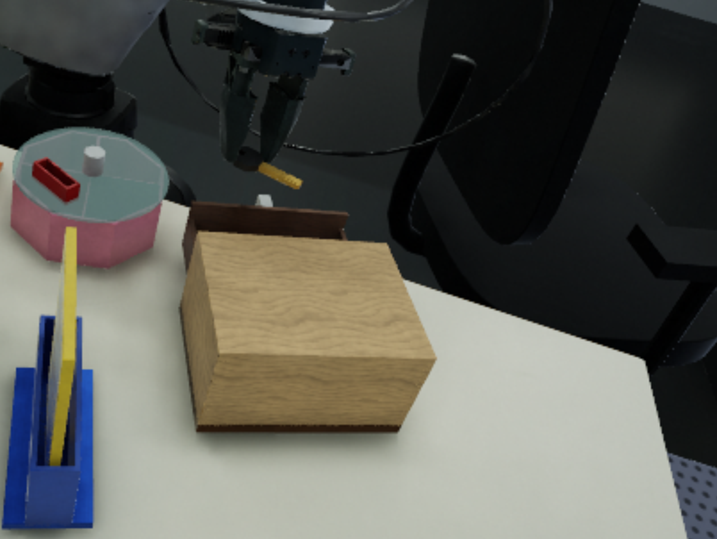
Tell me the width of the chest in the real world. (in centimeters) The chest: about 16.5 centimetres.
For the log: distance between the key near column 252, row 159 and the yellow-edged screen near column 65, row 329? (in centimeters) Somewhere around 21.4 centimetres.
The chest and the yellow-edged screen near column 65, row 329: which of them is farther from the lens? The chest, it's more distant.
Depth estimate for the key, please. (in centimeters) About 57.3 centimetres.
